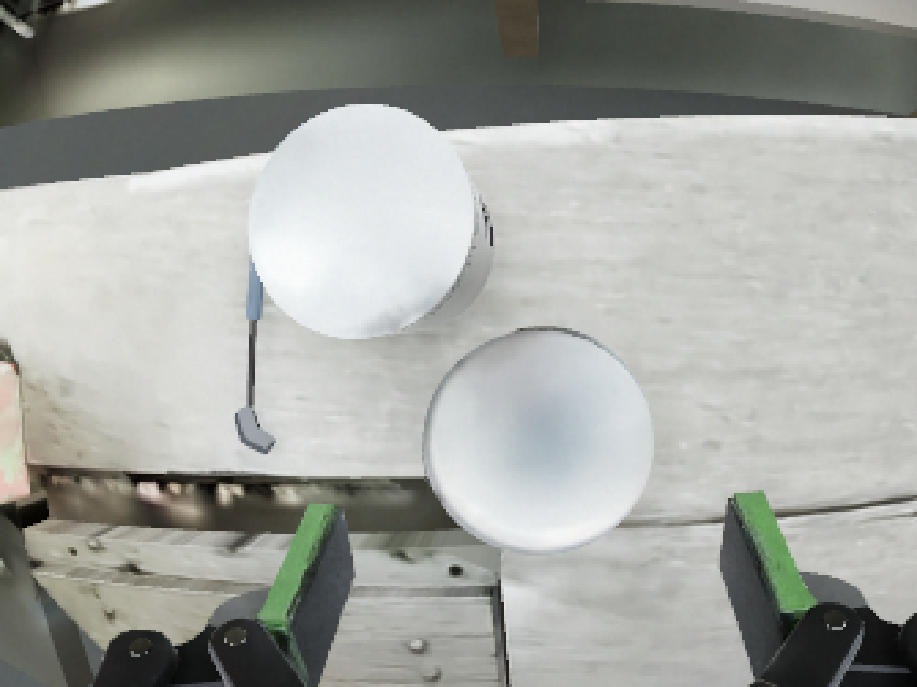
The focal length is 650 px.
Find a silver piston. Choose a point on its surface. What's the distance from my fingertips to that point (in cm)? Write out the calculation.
Where the fingertips would meet: pixel (534, 504), depth ~ 15.4 cm
Silver piston: pixel (362, 236), depth ~ 17.3 cm
Forward = object depth - fingertip depth = 17.3 - 15.4 = 1.9 cm
Right of the fingertips ~ -4.8 cm
Down from the fingertips ~ -6.8 cm
Straight-line distance = sqrt(forward**2 + right**2 + down**2) = sqrt(1.9**2 + (-4.8)**2 + (-6.8)**2) = 8.5 cm
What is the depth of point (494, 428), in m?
0.18
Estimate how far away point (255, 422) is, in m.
0.25
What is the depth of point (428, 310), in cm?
17.9
